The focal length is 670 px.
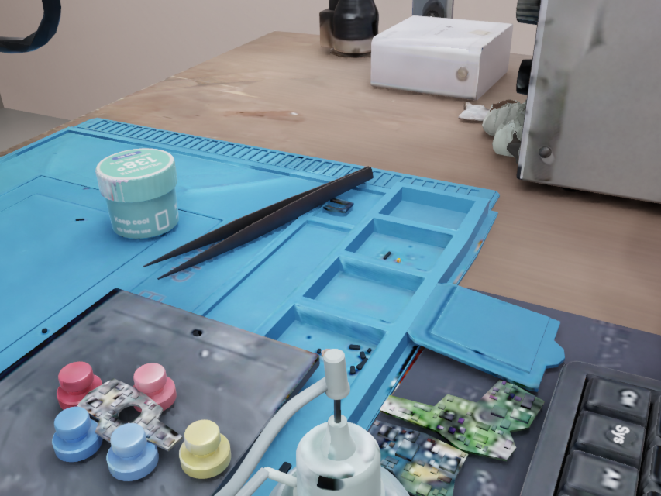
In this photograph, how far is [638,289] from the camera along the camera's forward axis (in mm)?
286

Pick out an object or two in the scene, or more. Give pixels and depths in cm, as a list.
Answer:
- white box [443, 53]: 48.5 cm
- small green circuit board [490, 413]: 22.0 cm
- tweezers [239, 232]: 31.5 cm
- green dropper bottle [335, 356]: 11.0 cm

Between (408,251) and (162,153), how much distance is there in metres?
0.132

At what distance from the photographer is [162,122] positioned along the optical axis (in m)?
0.473

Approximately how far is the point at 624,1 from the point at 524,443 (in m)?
0.205

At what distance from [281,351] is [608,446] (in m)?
0.106

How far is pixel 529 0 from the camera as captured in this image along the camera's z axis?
33.2 cm

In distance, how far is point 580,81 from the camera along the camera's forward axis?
325 mm

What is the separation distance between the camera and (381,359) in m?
0.235

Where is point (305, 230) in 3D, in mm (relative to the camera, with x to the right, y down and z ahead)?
(-12, -9, 331)

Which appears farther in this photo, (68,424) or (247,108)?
(247,108)

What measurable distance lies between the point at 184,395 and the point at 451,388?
9.2 cm

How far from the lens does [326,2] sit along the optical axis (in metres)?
1.896

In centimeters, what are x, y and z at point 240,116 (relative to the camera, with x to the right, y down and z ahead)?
(-6.5, -9.5, 47.9)

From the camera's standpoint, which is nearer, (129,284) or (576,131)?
(129,284)

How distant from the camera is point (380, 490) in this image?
0.415 feet

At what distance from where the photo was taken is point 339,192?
13.92 inches

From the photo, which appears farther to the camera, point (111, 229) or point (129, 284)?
point (111, 229)
